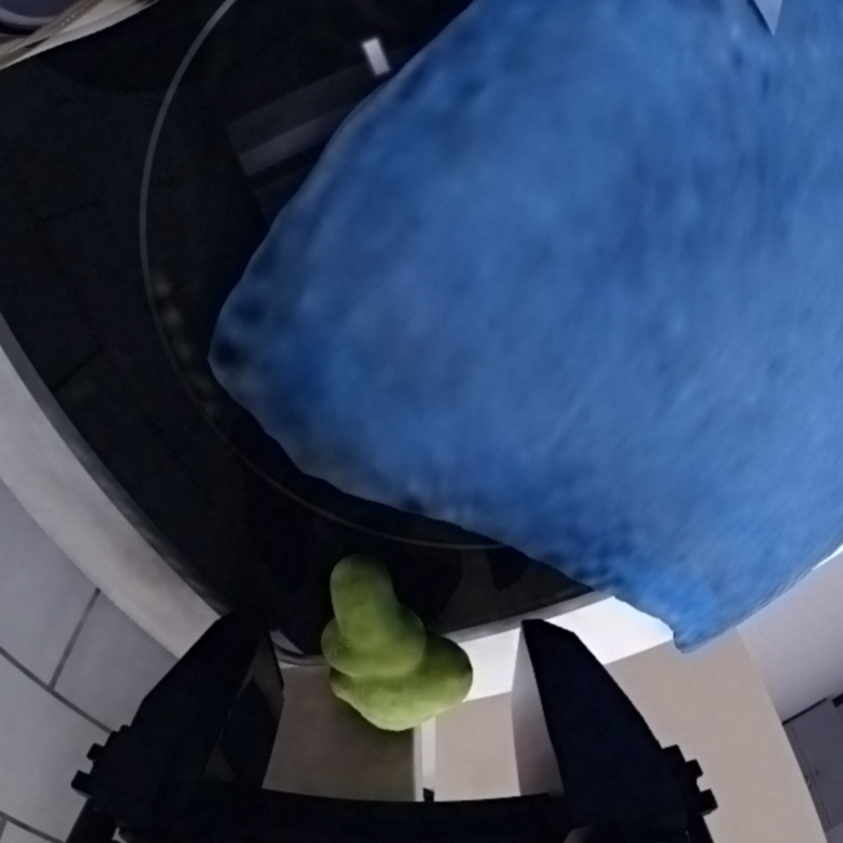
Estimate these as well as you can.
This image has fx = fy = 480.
Where does the spot at pixel 106,561 sit laterally compared with the fingertips? Report lengths in millimeters. -> 75 millimeters left
Align with the spot at pixel 203,569: left or right? -> left
How far in front of the end effector tip, along its axis, is the spot at pixel 644,617? Report lengths in millimeters. -> 19 millimeters
How far left/right must the TCP travel to sit in line with the spot at pixel 644,617? Report lengths in millimeters. -> 67 millimeters right
